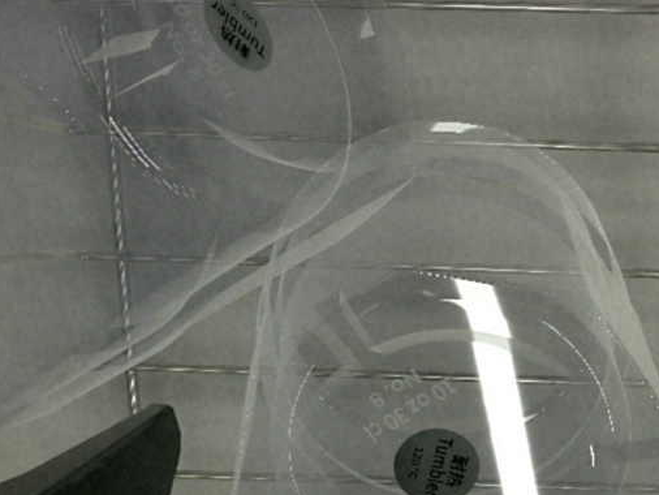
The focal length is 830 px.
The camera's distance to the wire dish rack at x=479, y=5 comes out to 18.4 cm.
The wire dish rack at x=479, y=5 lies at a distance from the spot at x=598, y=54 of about 4.4 cm.
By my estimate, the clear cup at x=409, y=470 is 12.3 cm from the camera.
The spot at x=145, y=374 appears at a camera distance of 25.0 cm.
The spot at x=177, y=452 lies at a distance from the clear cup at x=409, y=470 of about 4.7 cm.
